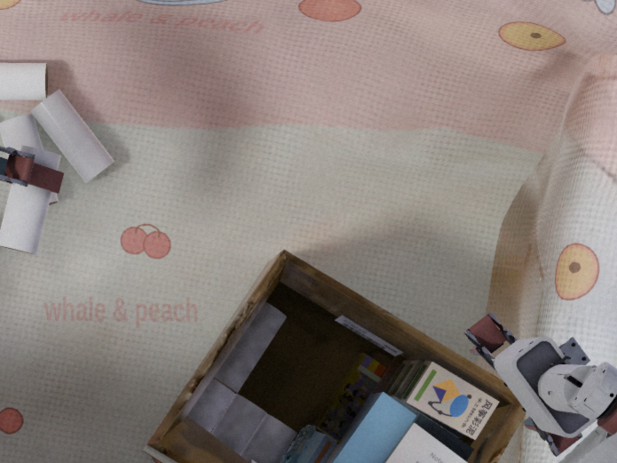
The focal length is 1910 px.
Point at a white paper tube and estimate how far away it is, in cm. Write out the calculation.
Location: (15, 223)
Edges: (4, 213), (44, 223)
Apparent size = √((44 − 4)² + (223 − 213)²) = 41 px
Physical size ≈ 4.0 cm
Depth = focal length × physical size / apparent size = 1910 × 4.0 / 41 = 186.3 cm
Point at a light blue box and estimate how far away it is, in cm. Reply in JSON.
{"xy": [353, 461], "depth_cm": 200.8}
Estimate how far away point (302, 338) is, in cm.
215.3
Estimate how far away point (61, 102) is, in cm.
211.5
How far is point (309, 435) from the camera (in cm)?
209.4
